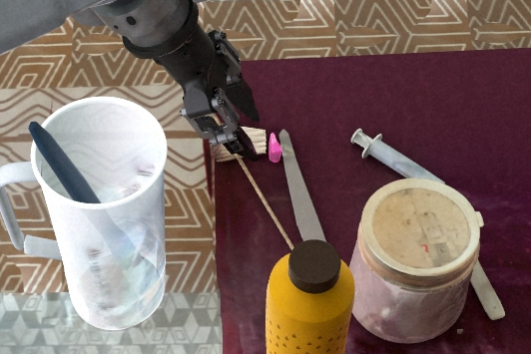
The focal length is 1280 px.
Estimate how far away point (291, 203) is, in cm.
122.6
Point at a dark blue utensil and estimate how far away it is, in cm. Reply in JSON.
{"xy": [72, 179], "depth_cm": 103.5}
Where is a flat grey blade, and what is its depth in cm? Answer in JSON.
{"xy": [302, 205], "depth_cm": 121.9}
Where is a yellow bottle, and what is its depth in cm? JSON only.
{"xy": [324, 317], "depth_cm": 97.0}
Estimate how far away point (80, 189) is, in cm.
104.6
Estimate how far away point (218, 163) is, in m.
1.26
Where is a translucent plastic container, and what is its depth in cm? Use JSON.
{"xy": [106, 249], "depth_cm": 104.1}
